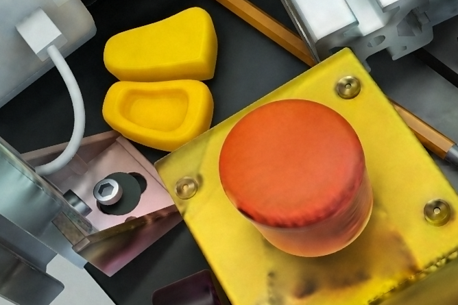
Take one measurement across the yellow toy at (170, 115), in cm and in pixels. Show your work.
True span ≈ 4.1 cm
Opposite edges: (103, 117), (212, 114)
Apparent span = √((212 - 103)² + (117 - 114)²) = 109 px
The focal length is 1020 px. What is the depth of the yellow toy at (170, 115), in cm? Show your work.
Depth = focal length · true span / apparent span = 1020 · 4.1 / 109 = 38.4 cm
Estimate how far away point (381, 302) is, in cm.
28.7
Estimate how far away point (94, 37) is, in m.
0.41
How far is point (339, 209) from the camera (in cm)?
25.3
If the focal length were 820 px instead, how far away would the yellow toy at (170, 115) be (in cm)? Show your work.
Depth = focal length · true span / apparent span = 820 · 4.1 / 109 = 30.8 cm
